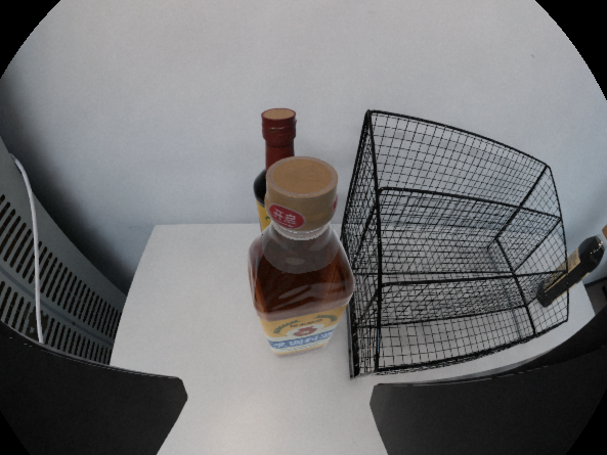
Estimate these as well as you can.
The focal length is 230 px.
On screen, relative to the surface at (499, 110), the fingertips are lower.
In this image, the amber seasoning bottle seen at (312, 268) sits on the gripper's right.
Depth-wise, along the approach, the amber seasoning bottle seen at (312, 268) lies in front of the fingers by 6 centimeters.
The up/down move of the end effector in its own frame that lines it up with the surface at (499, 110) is 23 centimeters up.
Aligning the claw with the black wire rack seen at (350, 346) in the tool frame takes 8 centimeters right and 12 centimeters down.
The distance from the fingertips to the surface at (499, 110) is 44 centimeters.
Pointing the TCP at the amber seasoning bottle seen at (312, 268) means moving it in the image up.
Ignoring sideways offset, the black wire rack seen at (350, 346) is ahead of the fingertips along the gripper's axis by 20 centimeters.
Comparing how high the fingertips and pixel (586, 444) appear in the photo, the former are higher.
